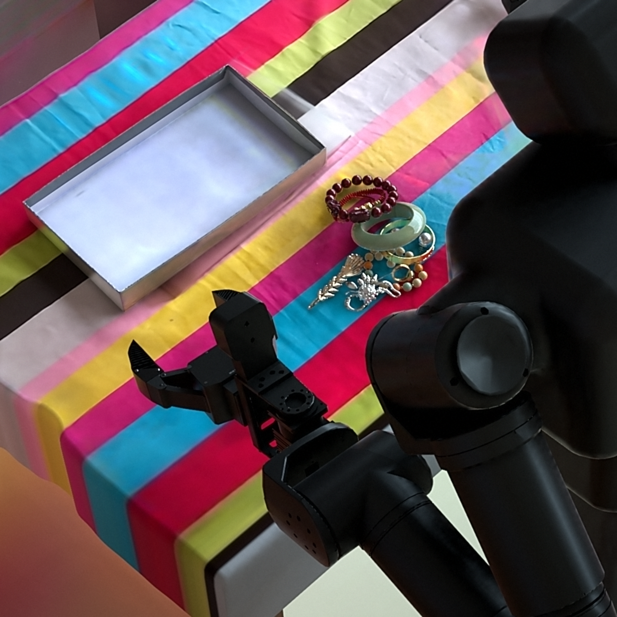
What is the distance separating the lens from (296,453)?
1949mm

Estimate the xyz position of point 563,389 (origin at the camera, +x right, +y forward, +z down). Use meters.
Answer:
(0.211, 1.778, 0.067)

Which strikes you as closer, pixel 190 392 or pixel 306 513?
pixel 306 513

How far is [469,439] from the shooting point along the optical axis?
1.720 meters

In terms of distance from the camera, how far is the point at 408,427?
178.7 centimetres

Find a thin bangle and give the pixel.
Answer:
(404,261)

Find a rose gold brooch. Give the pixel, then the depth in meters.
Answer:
(345, 273), 2.352 meters

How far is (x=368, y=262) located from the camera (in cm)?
235.9

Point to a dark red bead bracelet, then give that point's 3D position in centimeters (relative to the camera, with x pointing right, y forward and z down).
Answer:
(357, 217), at (5.4, 236.6, -10.1)

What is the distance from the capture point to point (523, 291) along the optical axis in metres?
1.730

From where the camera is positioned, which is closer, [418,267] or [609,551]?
[609,551]

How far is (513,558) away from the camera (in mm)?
1742

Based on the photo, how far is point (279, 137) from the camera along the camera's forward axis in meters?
2.478

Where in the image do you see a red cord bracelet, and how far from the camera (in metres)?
(349,197), 2.420 metres

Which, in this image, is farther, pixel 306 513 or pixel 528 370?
pixel 306 513

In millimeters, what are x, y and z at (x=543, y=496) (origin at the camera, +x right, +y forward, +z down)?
(189, 1735, 152)

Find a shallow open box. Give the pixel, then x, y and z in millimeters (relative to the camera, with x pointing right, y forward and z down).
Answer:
(130, 221), at (-200, 2415, -98)

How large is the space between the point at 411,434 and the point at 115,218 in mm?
734

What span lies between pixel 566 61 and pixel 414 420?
33.6cm

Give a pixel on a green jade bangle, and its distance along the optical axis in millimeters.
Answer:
(406, 236), 2341 millimeters

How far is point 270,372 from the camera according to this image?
6.565 feet

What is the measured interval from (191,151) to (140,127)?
0.211 feet

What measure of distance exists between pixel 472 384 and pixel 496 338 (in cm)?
4.4
